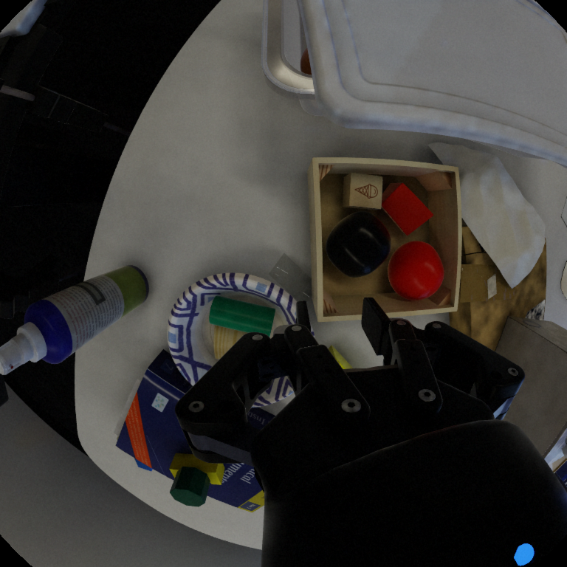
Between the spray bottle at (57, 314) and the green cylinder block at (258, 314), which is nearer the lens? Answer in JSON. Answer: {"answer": "spray bottle"}
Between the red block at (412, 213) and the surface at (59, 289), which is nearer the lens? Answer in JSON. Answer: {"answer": "red block at (412, 213)"}
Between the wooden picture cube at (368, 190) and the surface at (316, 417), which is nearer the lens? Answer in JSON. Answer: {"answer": "surface at (316, 417)"}
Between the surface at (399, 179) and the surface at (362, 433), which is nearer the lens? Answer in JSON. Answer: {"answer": "surface at (362, 433)"}
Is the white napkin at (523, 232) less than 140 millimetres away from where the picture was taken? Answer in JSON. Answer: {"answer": false}
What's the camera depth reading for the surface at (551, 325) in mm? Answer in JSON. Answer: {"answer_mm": 191}
